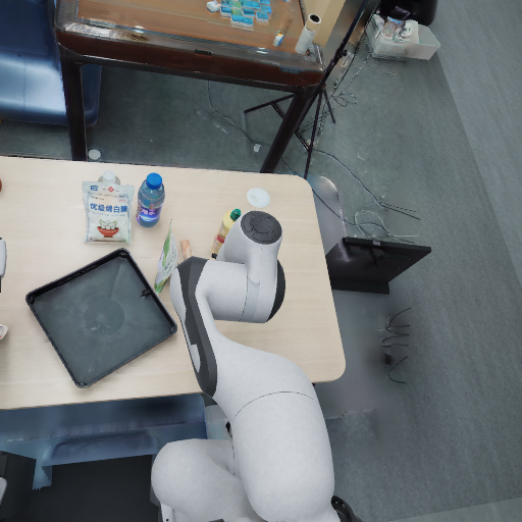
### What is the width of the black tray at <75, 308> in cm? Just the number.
28

